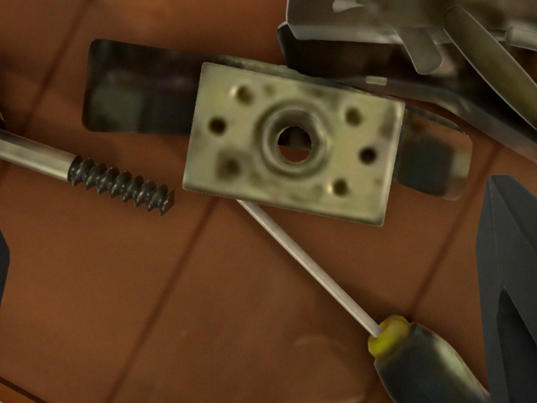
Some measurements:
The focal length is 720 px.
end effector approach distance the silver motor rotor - 6.6 centimetres
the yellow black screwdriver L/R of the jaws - Right
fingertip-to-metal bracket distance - 6.4 centimetres
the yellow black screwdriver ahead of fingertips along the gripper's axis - 3.6 centimetres
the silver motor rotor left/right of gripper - Left
